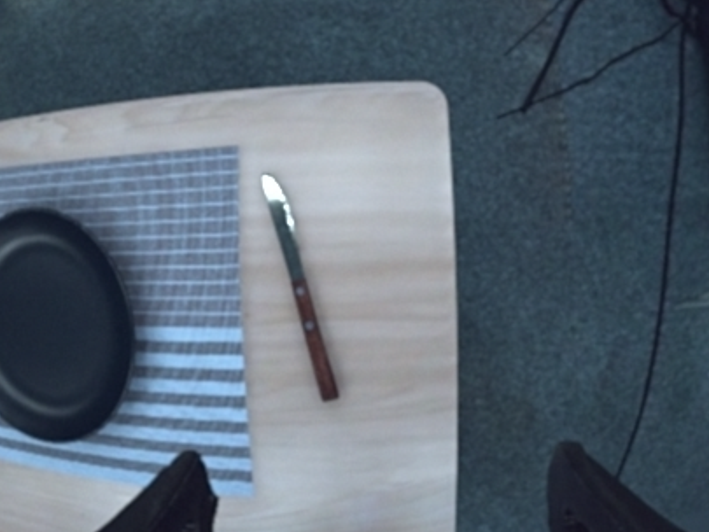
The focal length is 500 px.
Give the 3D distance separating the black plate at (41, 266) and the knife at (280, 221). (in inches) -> 8.9in.
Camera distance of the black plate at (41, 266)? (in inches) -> 15.3in.
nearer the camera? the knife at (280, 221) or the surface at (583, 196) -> The knife at (280, 221).
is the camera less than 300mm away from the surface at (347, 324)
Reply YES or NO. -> NO.
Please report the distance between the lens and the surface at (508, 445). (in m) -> 1.057m.
